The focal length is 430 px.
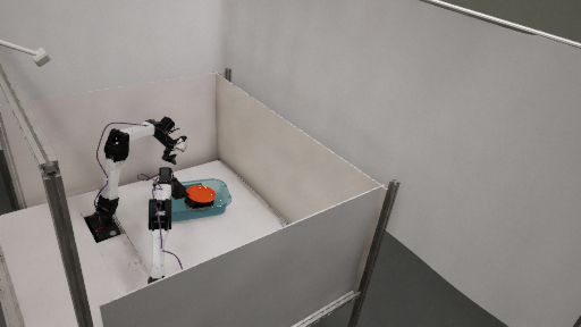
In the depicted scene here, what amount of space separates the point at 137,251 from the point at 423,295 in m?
1.95

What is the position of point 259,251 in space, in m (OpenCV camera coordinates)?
(-0.099, 0.280, 1.368)

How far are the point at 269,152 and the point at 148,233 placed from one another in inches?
27.96

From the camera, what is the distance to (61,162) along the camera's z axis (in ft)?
7.00

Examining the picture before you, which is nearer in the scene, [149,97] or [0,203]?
[149,97]

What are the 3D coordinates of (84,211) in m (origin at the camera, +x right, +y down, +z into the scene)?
(-1.023, 0.240, 2.138)

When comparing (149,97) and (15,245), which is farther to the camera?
(149,97)

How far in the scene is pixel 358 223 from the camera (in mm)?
1679

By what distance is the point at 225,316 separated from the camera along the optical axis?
143.1 cm

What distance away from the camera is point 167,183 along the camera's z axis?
1.93m

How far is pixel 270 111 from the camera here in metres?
2.10

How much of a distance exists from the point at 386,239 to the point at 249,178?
143.9 cm

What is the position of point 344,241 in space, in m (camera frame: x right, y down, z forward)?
(0.211, 0.304, 1.684)

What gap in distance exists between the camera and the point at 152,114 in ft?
7.56

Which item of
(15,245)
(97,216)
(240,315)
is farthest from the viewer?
(97,216)

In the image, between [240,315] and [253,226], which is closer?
[240,315]

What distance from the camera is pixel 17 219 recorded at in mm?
2041

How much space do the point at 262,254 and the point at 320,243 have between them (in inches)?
10.89

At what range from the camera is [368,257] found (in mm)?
1900

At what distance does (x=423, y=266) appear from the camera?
3.18 meters

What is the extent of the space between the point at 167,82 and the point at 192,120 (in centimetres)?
29.3

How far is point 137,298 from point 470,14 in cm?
123.7

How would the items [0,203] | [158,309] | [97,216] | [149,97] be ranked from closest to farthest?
[158,309] → [97,216] → [149,97] → [0,203]
